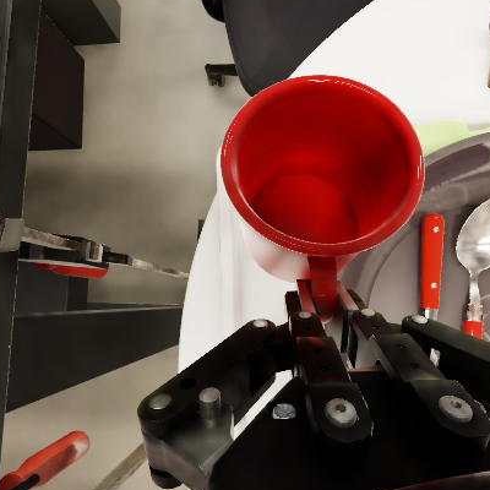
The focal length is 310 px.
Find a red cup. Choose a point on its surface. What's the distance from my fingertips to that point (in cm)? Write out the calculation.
Where the fingertips would meet: at (316, 298), depth ~ 17.1 cm
Red cup: at (315, 210), depth ~ 21.7 cm
Forward = object depth - fingertip depth = 21.7 - 17.1 = 4.6 cm
Right of the fingertips ~ 0.8 cm
Down from the fingertips ~ -5.9 cm
Distance = sqrt(forward**2 + right**2 + down**2) = sqrt(4.6**2 + 0.8**2 + (-5.9)**2) = 7.5 cm
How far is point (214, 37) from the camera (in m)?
1.112
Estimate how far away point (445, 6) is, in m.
0.313
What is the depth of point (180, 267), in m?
1.068
